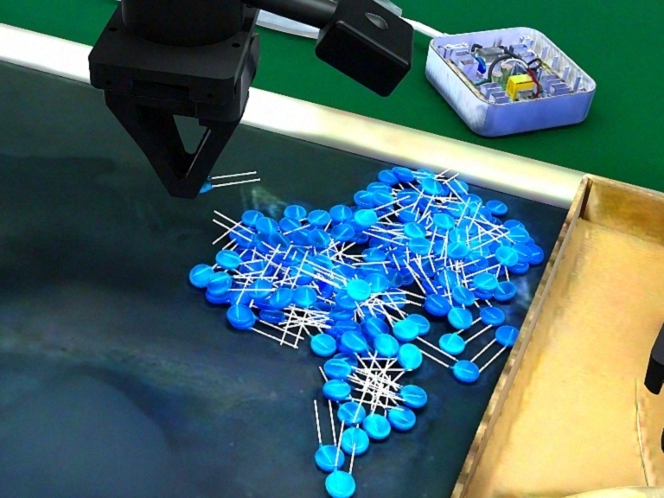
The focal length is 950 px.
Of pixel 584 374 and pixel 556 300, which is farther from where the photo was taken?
pixel 556 300

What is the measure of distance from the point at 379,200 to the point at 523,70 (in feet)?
0.685

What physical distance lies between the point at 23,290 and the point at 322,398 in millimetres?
170

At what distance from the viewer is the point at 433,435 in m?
0.455

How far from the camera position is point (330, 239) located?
1.774 feet

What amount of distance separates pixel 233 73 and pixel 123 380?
0.522ft

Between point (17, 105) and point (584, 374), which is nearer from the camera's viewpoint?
point (584, 374)

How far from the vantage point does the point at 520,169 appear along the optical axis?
0.626 m

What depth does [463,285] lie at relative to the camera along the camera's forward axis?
538mm

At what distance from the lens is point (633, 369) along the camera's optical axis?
19.55 inches

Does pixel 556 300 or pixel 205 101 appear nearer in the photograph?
pixel 205 101

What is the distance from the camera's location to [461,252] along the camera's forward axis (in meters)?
0.539

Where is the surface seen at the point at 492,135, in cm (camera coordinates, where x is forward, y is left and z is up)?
(66.5, -11.2, 8.0)

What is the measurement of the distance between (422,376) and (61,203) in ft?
0.775

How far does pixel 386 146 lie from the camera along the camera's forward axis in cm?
63.2

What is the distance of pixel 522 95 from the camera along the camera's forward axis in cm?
68.8

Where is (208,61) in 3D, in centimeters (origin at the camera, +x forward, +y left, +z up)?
(42.3, 5.5, 8.3)
